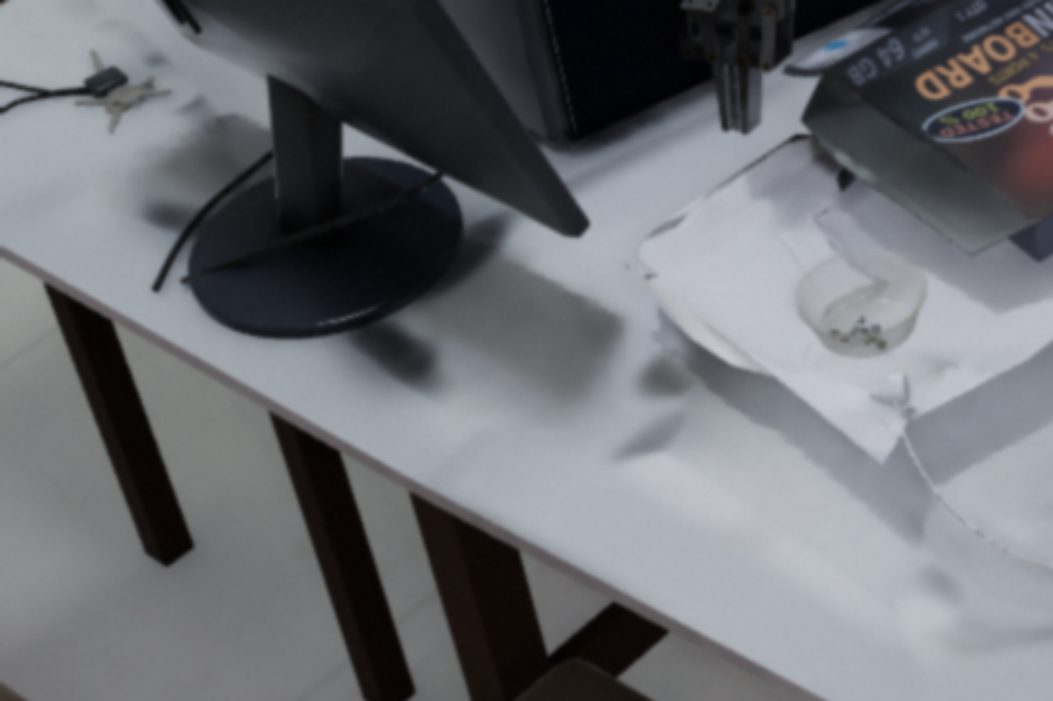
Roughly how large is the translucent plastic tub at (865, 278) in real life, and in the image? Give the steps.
Actual size ≈ 9.3 cm
Opposite edges: (795, 304), (922, 304)
Apparent size = 922 − 795 = 127 px
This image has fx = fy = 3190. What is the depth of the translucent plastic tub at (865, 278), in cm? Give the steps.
Distance from the camera = focal length × actual size ÷ apparent size = 3190 × 9.3 ÷ 127 = 233.6 cm
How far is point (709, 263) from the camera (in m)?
2.376
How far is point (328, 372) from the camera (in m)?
2.401
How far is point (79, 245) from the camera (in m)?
2.566
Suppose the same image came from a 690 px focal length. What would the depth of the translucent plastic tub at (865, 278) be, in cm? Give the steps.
Distance from the camera = focal length × actual size ÷ apparent size = 690 × 9.3 ÷ 127 = 50.5 cm
